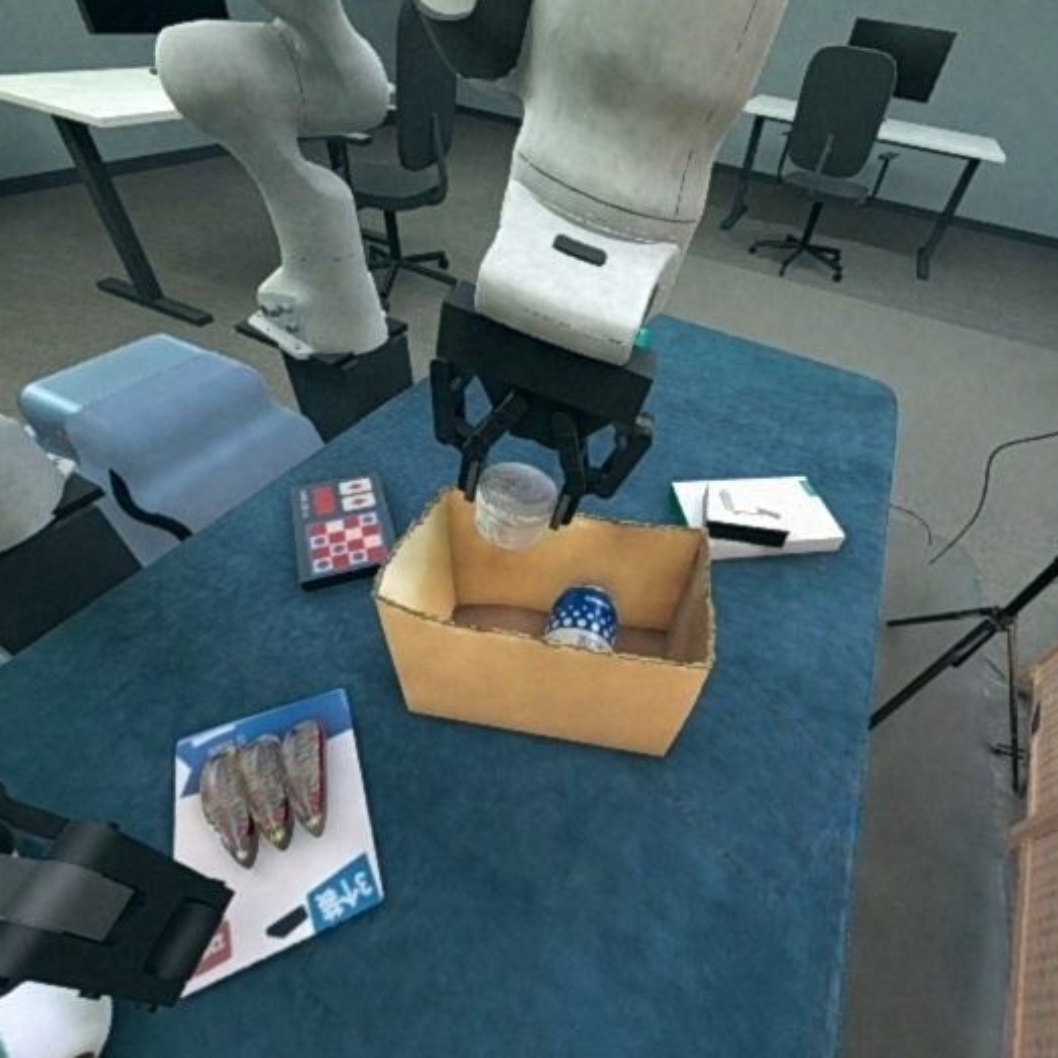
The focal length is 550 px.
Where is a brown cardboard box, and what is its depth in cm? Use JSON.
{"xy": [443, 614], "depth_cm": 51.8}
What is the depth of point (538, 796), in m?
0.437
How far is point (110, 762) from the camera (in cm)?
42.2
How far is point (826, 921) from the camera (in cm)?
39.7
